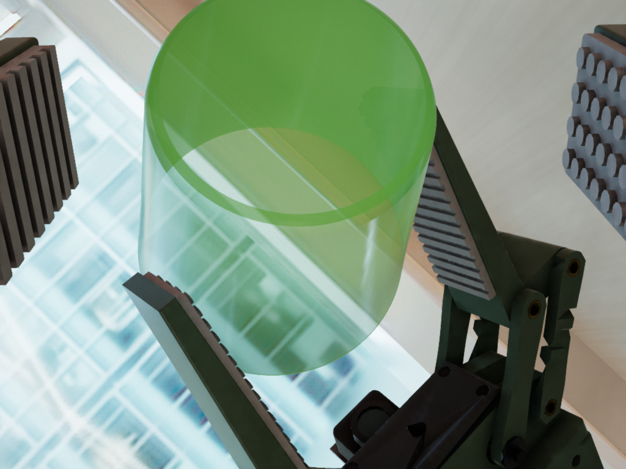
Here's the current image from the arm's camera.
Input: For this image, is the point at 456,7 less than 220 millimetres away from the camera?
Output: no
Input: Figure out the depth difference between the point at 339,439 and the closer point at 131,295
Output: I'd say 90 millimetres.
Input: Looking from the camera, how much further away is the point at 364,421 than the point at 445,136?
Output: Estimated 69 millimetres.
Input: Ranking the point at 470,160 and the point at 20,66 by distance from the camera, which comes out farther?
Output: The point at 470,160 is further away.
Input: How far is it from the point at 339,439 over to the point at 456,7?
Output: Around 303 millimetres.
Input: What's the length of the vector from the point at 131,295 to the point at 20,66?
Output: It's about 86 millimetres.
